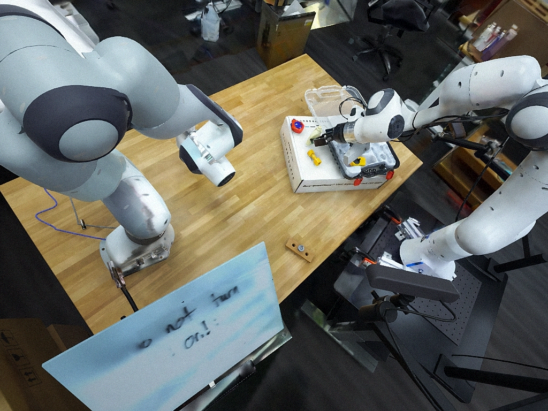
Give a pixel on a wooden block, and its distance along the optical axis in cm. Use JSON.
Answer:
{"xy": [291, 248], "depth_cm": 101.3}

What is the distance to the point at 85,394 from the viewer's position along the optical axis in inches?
18.00

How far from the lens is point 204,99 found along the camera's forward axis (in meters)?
0.540

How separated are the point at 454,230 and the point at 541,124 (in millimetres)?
414

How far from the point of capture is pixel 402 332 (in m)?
0.990

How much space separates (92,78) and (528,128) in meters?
0.777

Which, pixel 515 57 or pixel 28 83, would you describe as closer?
pixel 28 83

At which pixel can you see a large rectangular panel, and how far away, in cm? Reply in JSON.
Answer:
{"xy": [188, 337], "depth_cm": 54.1}

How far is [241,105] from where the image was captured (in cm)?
129.0

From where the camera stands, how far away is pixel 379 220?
119.3 cm

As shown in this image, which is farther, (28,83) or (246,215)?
(246,215)

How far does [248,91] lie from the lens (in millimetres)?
1339

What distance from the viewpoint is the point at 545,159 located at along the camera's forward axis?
0.599m

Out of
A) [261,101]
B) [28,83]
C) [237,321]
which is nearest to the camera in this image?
[28,83]

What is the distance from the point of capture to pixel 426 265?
965 millimetres

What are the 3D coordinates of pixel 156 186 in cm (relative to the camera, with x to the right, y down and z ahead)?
(-44.6, -7.2, 102.2)

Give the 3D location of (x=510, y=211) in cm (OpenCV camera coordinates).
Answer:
(59.4, 1.4, 67.7)

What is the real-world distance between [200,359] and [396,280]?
0.439 meters

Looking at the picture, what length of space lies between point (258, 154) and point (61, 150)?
2.980ft
